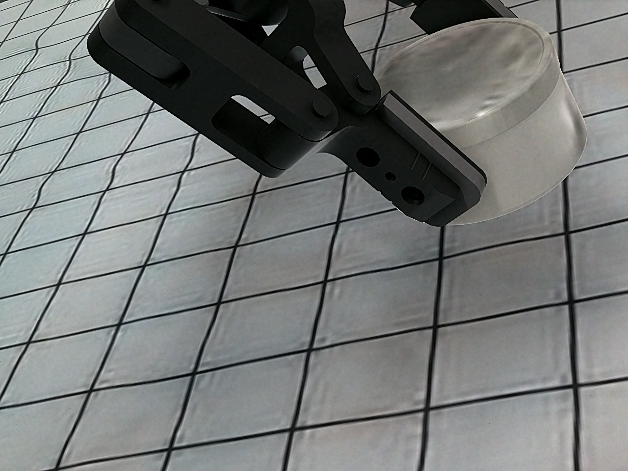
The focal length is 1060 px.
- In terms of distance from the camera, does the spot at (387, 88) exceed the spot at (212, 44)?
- yes
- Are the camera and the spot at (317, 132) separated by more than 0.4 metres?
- no
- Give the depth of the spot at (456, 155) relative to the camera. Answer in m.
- Approximately 0.281 metres.
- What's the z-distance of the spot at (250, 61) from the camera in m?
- Close to 0.251 metres.
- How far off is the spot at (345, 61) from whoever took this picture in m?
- Its depth is about 0.270 metres.
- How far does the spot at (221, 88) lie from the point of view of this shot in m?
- Somewhere near 0.252 metres.
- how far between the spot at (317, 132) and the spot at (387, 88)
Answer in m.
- Roughly 0.064 metres in a straight line.
